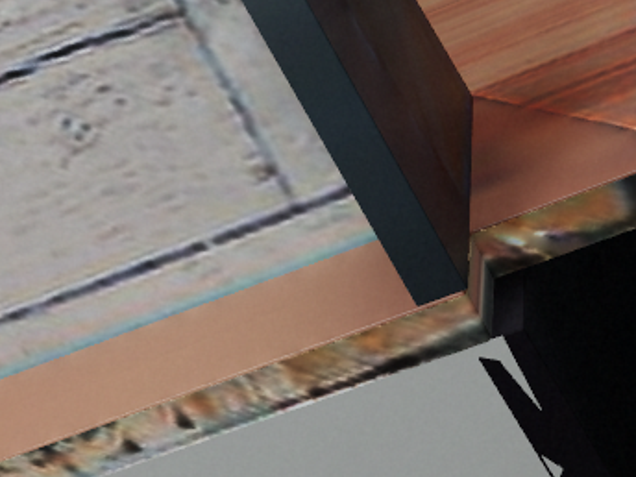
Query: Along the viewing direction, how far away is the spot at pixel column 622, row 246?
Result: Approximately 52.0 cm
Query: Is the spot at pixel column 85, row 134 less than 60 cm away from where the picture was taken?
Result: Yes
Query: Distance of the spot at pixel column 169, row 137 from the lens?
Result: Approximately 42.9 cm
Query: the depth at the spot at pixel column 359, row 196?
Result: Approximately 39.2 cm
